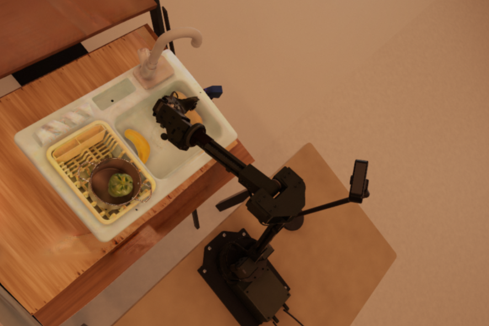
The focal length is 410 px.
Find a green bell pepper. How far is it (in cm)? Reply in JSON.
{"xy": [126, 186], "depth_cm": 81.5}
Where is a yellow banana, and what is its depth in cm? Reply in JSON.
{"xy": [145, 151], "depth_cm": 89.7}
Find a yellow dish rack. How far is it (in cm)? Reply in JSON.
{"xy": [97, 131], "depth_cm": 84.6}
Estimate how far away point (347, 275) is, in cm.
115.5
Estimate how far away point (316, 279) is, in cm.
110.5
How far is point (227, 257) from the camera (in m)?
0.913
